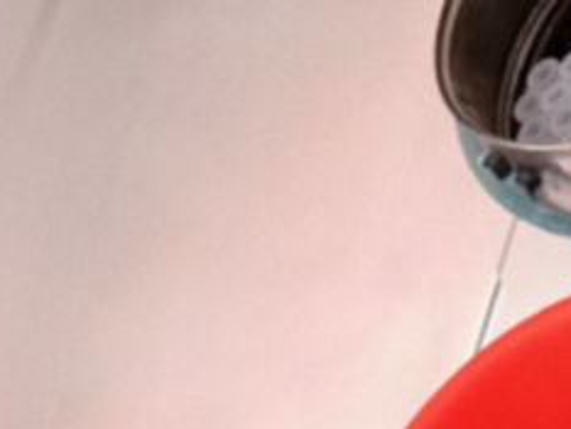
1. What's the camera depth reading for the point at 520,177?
The estimated depth of the point at 520,177 from the camera is 1.87 m.
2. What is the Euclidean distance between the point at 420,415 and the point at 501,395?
The Euclidean distance from the point at 420,415 to the point at 501,395 measures 0.05 m.
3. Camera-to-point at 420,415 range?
The point at 420,415 lies at roughly 1.87 m from the camera.
